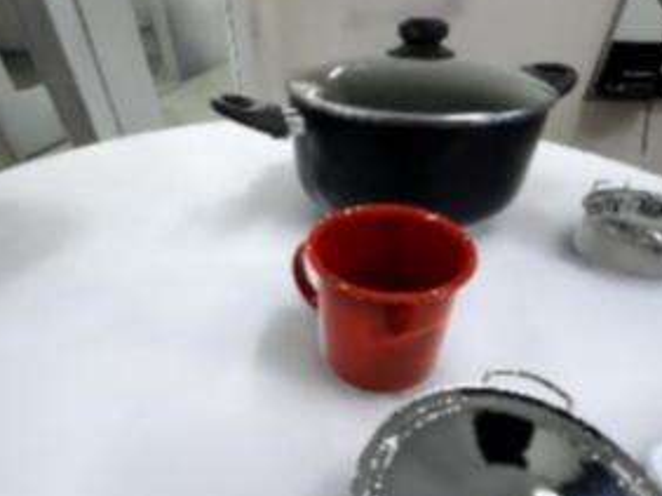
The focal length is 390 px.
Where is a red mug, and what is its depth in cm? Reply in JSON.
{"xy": [374, 325], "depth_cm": 19.3}
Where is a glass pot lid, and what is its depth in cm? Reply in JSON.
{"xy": [442, 97], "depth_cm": 28.6}
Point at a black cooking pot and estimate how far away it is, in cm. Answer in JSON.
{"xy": [409, 163], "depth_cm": 29.9}
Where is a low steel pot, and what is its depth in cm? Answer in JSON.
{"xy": [660, 266], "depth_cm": 30.9}
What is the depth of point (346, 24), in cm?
149.1
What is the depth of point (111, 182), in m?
0.464
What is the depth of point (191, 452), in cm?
20.5
